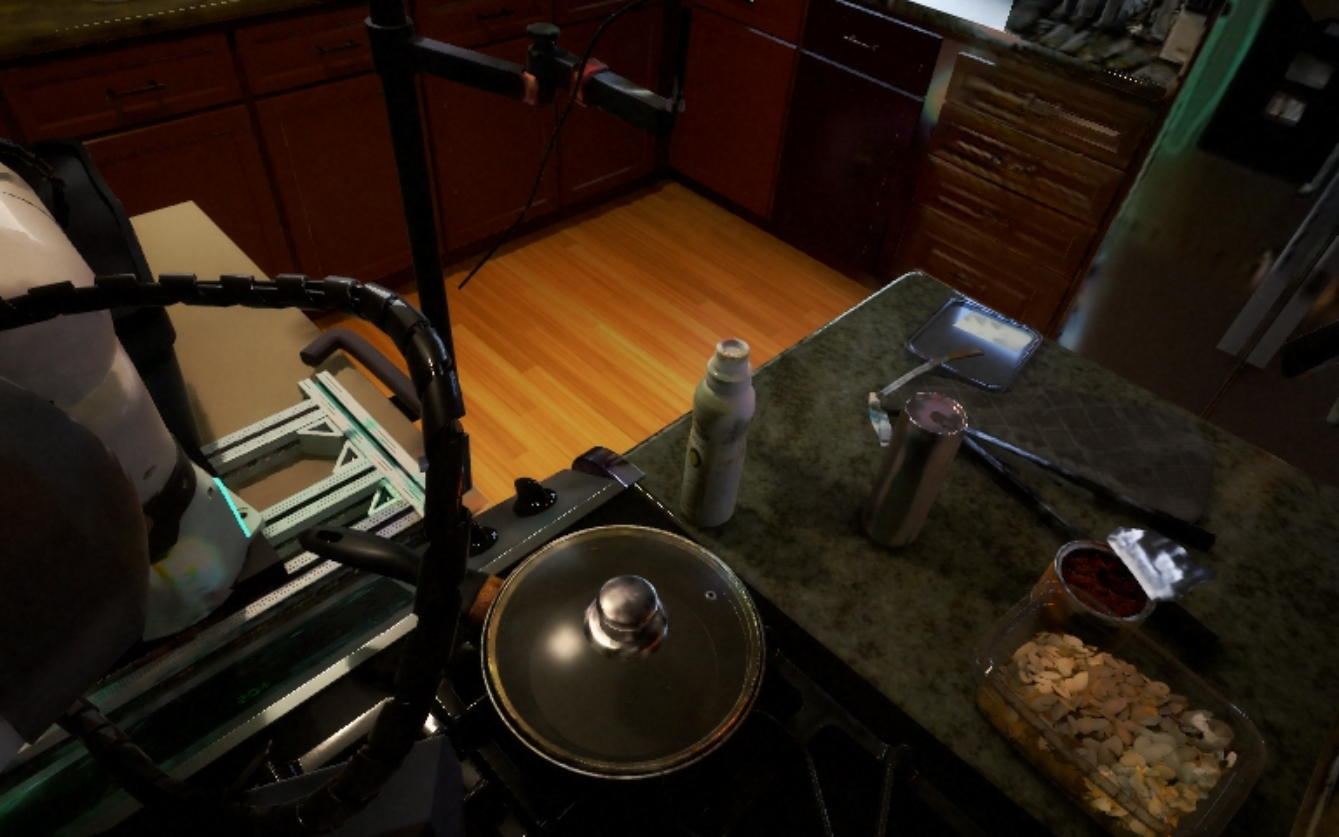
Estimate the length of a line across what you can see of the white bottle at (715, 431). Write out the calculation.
Actual size ≈ 4.8 cm
Edges: (691, 428), (746, 435)
Apparent size = √((746 - 691)² + (435 - 428)²) = 55 px
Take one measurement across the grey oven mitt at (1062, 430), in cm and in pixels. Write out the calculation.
Actual size ≈ 35.2 cm
Edges: (887, 386), (1213, 468)
Apparent size = √((1213 - 887)² + (468 - 386)²) = 336 px
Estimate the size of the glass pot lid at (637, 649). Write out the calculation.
Actual size ≈ 18.9 cm
Edges: (486, 649), (759, 649)
Apparent size = 759 - 486 = 273 px
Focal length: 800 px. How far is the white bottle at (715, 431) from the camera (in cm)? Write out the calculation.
Distance from the camera = focal length × actual size / apparent size = 800 × 4.8 / 55 = 69.8 cm
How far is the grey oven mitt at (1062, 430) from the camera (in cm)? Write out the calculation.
Distance from the camera = focal length × actual size / apparent size = 800 × 35.2 / 336 = 83.8 cm
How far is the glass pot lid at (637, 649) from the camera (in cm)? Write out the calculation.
Distance from the camera = focal length × actual size / apparent size = 800 × 18.9 / 273 = 55.4 cm
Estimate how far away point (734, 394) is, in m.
0.655
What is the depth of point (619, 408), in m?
2.211
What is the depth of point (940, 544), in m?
0.774
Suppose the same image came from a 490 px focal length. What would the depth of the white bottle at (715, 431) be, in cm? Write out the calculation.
Distance from the camera = focal length × actual size / apparent size = 490 × 4.8 / 55 = 42.8 cm
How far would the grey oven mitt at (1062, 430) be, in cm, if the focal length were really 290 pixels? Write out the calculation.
Distance from the camera = focal length × actual size / apparent size = 290 × 35.2 / 336 = 30.4 cm
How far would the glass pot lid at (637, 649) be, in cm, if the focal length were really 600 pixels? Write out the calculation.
Distance from the camera = focal length × actual size / apparent size = 600 × 18.9 / 273 = 41.5 cm
